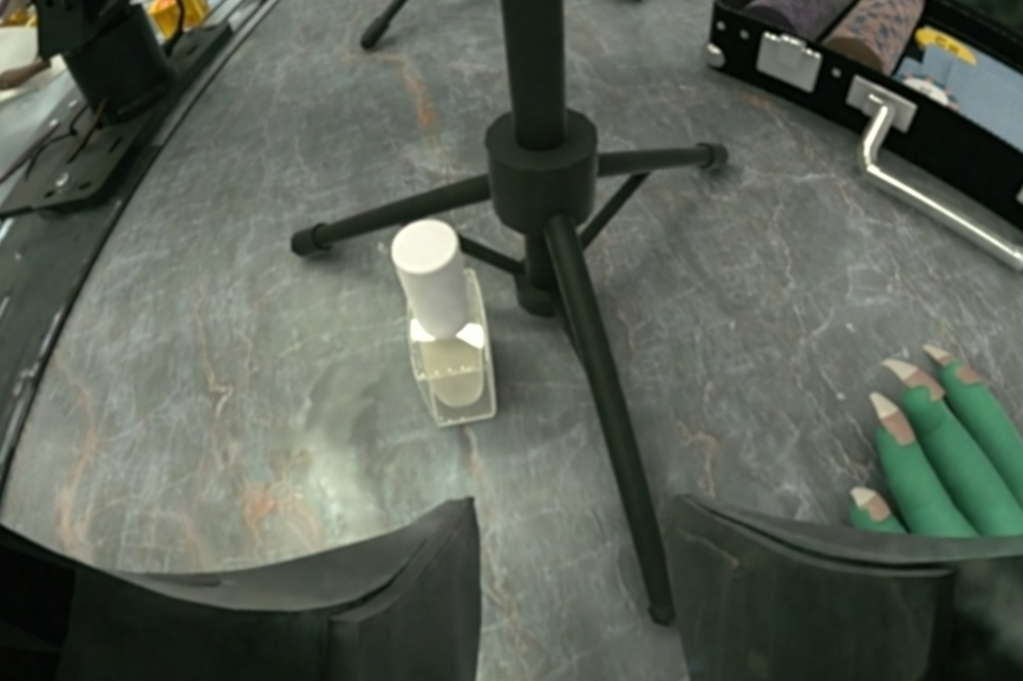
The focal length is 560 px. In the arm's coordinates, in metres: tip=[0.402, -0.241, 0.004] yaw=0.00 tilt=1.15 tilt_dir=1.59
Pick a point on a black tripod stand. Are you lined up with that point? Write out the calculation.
Black tripod stand: at (549, 136)
Where the gripper would land, going straight down: (572, 548)
Offset right in the image ≈ -0.004 m
Offset up in the image ≈ 0.073 m
Image right, in the arm's axes = (cos(yaw), sin(yaw)) = (cos(0.00), sin(0.00)) = (1.000, 0.000)
Image up, in the arm's axes = (-sin(yaw), cos(yaw)) = (0.000, 1.000)
Move = offset right × image right + offset up × image up = -0.004 × (1.000, 0.000) + 0.073 × (0.000, 1.000) = (-0.004, 0.073) m
Target = tip + move = (0.402, -0.241) + (-0.004, 0.073) = (0.398, -0.168) m
Distance to move = √((-0.004)² + 0.073²) = 0.073 m
Lined up (within 0.02 m)? 0.073 ≥ 0.02, so no
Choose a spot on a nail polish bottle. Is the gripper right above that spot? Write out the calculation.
Nail polish bottle: at (466, 375)
Where the gripper would land, going straight down: (572, 548)
Offset right in the image ≈ -0.027 m
Offset up in the image ≈ 0.038 m
Image right, in the arm's axes = (cos(yaw), sin(yaw)) = (cos(0.00), sin(0.00)) = (1.000, 0.000)
Image up, in the arm's axes = (-sin(yaw), cos(yaw)) = (0.000, 1.000)
Move = offset right × image right + offset up × image up = -0.027 × (1.000, 0.000) + 0.038 × (0.000, 1.000) = (-0.027, 0.038) m
Target = tip + move = (0.402, -0.241) + (-0.027, 0.038) = (0.375, -0.203) m
Distance to move = √((-0.027)² + 0.038²) = 0.047 m
Lined up (within 0.02 m)? 0.047 ≥ 0.02, so no
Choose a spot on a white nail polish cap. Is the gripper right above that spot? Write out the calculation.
White nail polish cap: at (427, 275)
Where the gripper would land, going straight down: (572, 548)
Offset right in the image ≈ -0.032 m
Offset up in the image ≈ 0.045 m
Image right, in the arm's axes = (cos(yaw), sin(yaw)) = (cos(0.00), sin(0.00)) = (1.000, 0.000)
Image up, in the arm's axes = (-sin(yaw), cos(yaw)) = (0.000, 1.000)
Move = offset right × image right + offset up × image up = -0.032 × (1.000, 0.000) + 0.045 × (0.000, 1.000) = (-0.032, 0.045) m
Target = tip + move = (0.402, -0.241) + (-0.032, 0.045) = (0.370, -0.196) m
Distance to move = √((-0.032)² + 0.045²) = 0.055 m
Lined up (within 0.02 m)? 0.055 ≥ 0.02, so no
